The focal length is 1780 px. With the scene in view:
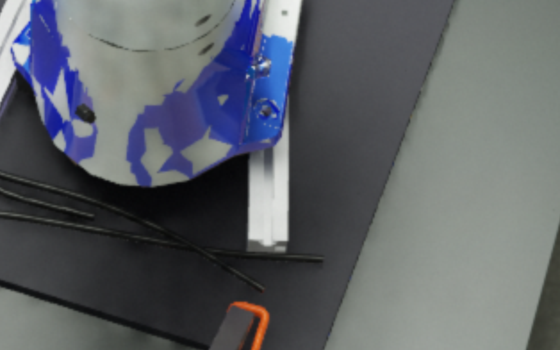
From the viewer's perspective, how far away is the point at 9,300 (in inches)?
46.50

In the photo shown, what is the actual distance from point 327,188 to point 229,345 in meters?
0.15

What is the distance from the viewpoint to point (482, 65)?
1285 mm

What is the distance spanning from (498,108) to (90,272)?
316 millimetres

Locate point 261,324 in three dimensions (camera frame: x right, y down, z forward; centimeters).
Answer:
(-1.2, 9.6, 115.6)

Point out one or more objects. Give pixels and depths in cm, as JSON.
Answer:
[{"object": "cord", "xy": [29, 200], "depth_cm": 119.2}]

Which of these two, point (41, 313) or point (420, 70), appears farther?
point (420, 70)

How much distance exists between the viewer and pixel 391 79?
1.26 metres

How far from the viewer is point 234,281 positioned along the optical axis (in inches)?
46.60

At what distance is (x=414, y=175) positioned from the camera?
4.073 ft

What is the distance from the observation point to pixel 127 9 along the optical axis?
1006 mm

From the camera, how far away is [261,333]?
115.3 centimetres

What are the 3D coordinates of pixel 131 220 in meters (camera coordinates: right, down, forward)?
(-0.099, 0.030, 1.193)

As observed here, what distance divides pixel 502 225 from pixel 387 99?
0.395 ft

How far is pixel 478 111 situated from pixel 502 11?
3.44 inches

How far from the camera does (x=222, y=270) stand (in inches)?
46.72

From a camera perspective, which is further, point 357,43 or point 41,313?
point 357,43
